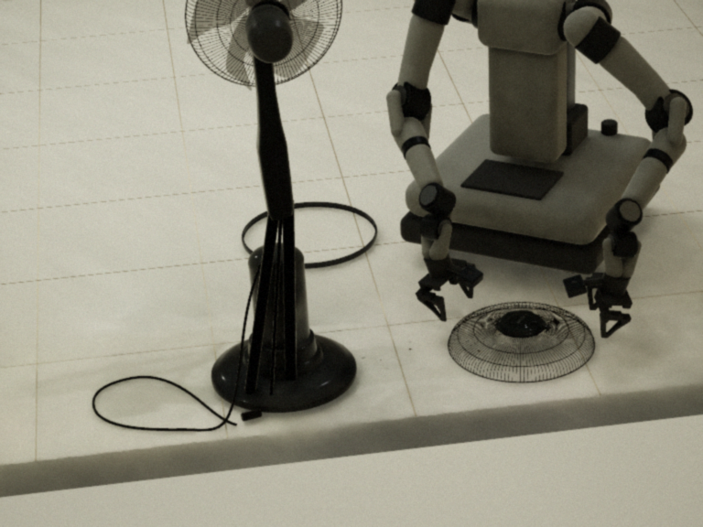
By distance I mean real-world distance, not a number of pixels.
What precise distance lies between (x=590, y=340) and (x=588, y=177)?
476 mm

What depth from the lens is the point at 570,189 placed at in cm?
449.9

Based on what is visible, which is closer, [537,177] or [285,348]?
[285,348]

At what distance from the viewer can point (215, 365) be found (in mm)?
4218

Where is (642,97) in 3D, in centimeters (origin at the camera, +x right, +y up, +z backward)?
(63.3, 36.2, -427.6)

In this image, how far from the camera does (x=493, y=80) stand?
14.825ft

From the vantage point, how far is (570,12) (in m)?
4.348

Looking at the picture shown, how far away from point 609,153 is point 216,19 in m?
1.205

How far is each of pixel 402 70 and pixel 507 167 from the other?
1.222 feet

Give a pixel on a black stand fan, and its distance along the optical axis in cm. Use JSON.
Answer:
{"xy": [288, 40], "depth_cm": 379.1}

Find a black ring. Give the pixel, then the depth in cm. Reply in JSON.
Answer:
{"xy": [373, 240], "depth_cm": 472.5}

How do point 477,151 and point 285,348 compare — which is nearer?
point 285,348

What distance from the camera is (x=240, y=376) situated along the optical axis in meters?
4.141

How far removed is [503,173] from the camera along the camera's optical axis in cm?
457.6

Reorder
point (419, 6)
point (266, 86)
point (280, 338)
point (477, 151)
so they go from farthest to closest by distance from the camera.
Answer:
point (477, 151), point (419, 6), point (280, 338), point (266, 86)

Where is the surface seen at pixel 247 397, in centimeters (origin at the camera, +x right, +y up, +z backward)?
(-21.6, -27.9, -409.2)

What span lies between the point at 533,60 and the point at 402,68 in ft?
0.980

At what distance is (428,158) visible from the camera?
14.182 feet

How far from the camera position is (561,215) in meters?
4.418

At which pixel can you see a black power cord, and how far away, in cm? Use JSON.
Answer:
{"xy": [229, 422], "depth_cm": 405.5}
